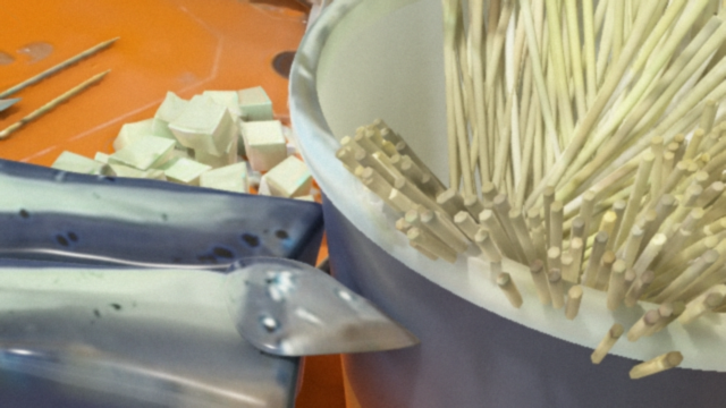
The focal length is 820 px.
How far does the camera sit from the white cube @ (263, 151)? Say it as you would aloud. Nineteen inches
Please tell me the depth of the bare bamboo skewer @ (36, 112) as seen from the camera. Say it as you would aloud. Twenty inches
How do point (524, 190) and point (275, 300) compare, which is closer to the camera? Point (275, 300)
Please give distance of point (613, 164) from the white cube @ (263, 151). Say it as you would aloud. Nine inches
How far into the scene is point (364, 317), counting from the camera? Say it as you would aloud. Ten inches
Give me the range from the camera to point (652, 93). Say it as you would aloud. Eleven inches
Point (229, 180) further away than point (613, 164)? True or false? True
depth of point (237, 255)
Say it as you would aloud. Eleven inches
